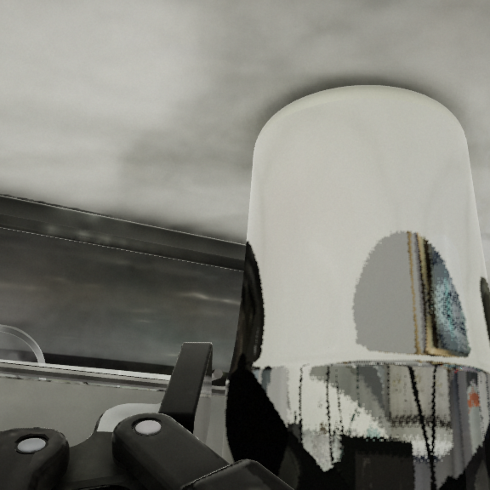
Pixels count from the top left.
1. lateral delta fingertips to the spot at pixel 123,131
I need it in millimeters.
Maybe 70 millimeters left.
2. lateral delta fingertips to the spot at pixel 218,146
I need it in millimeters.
Maybe 43 millimeters left.
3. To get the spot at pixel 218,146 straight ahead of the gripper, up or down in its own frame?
Shift up.
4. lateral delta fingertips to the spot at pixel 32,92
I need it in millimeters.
Maybe 89 millimeters left.
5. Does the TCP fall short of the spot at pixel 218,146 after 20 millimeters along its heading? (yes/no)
yes
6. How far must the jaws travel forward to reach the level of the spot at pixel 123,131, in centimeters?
That'd be 2.7 centimeters.
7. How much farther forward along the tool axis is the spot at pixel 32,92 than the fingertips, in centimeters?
1.2 centimeters ahead.
